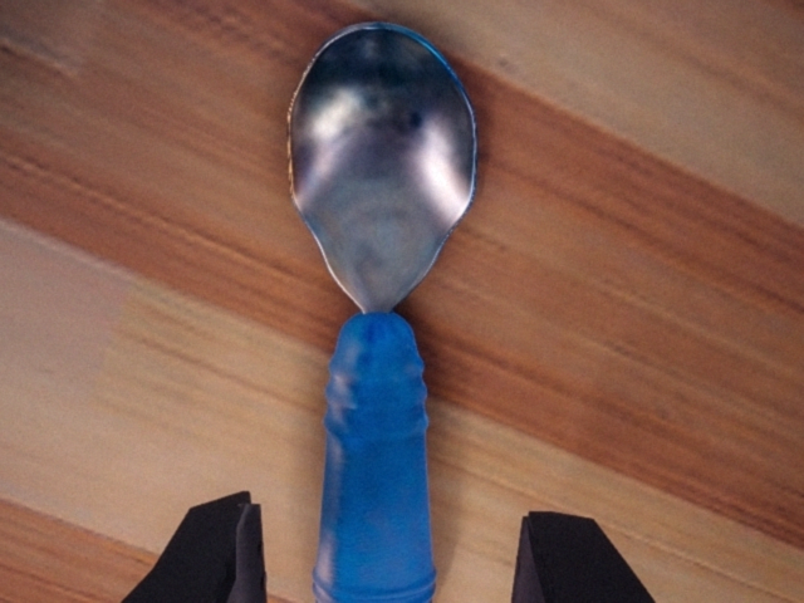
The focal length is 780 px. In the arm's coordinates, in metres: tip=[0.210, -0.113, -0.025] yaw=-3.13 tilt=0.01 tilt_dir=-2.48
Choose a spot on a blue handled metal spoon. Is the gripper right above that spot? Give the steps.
Blue handled metal spoon: pixel (387, 233)
Where the gripper would land: (398, 524)
Error right in the picture ≈ -0.001 m
Error up in the picture ≈ 0.051 m
Picture right, in the arm's axes = (cos(yaw), sin(yaw)) = (cos(-3.13), sin(-3.13)) = (-1.000, -0.012)
Picture up, in the arm's axes = (-sin(yaw), cos(yaw)) = (0.012, -1.000)
Move = error right × picture right + error up × picture up = -0.001 × (-1.000, -0.012) + 0.051 × (0.012, -1.000) = (0.002, -0.051) m
Goal = tip + move = (0.210, -0.113) + (0.002, -0.051) = (0.212, -0.164) m
Length of the move = √(0.002² + (-0.051)²) = 0.051 m
Lined up (within 0.02 m)? 0.051 ≥ 0.02, so no
